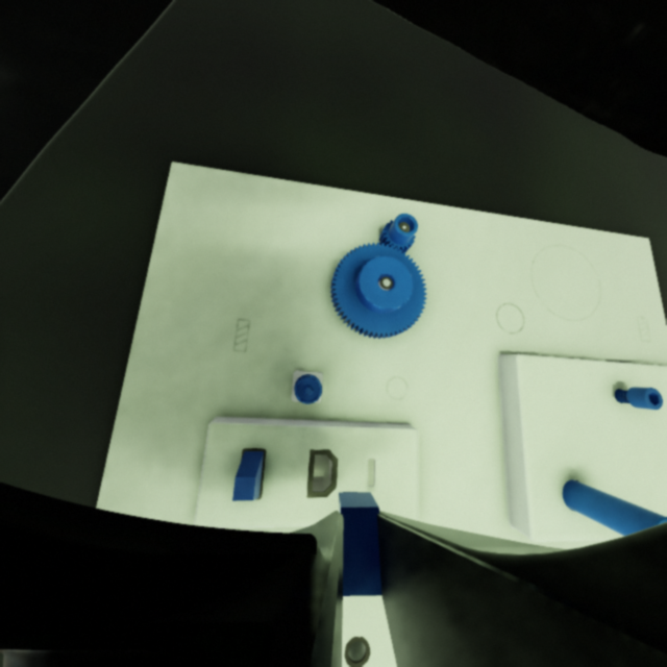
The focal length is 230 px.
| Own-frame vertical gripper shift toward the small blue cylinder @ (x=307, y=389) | up |
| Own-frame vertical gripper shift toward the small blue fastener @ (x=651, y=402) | up |
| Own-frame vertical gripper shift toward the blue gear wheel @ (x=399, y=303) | up |
